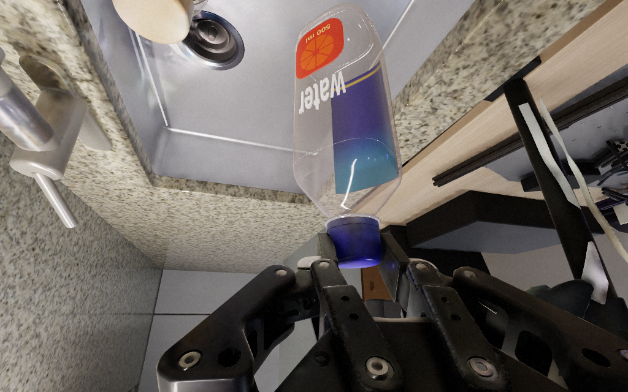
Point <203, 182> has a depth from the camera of 66.8 cm.
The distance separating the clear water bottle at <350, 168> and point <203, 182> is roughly 58.8 cm.
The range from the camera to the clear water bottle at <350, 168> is 15.1 cm.
